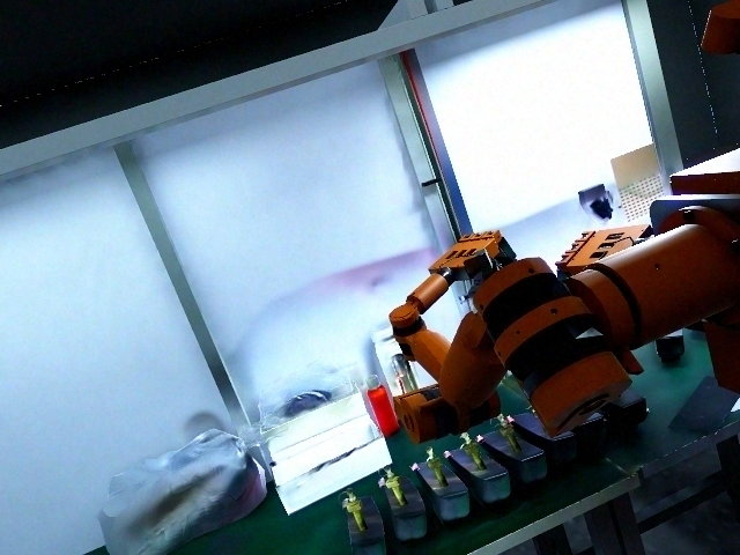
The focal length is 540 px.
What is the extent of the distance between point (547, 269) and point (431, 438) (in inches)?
14.68

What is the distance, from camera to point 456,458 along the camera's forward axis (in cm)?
108.6

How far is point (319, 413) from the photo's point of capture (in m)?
1.291

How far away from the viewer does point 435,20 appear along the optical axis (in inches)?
41.37

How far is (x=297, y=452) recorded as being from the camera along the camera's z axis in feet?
4.241

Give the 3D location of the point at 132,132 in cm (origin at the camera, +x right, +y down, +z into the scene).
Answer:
(-42.1, -25.7, 96.4)

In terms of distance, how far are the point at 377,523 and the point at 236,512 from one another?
42.8cm

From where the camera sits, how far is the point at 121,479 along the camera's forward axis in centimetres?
125.9

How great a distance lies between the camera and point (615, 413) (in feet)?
3.442

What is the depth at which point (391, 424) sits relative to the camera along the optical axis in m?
1.364

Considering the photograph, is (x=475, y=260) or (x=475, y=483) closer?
(x=475, y=483)

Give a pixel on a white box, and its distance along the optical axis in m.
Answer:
(305,491), 1.187 m

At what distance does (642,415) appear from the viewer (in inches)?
40.69

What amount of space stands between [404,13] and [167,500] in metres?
1.146

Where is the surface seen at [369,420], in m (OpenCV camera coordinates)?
(-0.001, 0.347, 1.322)

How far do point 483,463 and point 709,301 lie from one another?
1.833 ft

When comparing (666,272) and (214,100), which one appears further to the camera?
(214,100)
